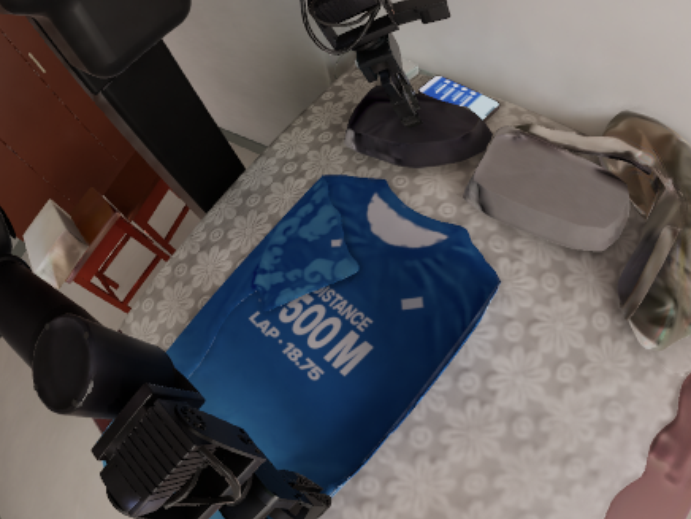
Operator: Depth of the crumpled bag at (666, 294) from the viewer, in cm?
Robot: ~38.9 cm
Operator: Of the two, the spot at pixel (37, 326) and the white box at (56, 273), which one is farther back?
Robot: the white box at (56, 273)
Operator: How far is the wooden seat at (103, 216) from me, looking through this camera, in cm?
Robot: ~131.9 cm
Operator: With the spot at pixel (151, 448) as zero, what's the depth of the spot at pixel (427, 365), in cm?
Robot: ~28.9 cm
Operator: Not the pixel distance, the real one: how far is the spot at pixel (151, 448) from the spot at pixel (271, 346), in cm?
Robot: ~35.1 cm
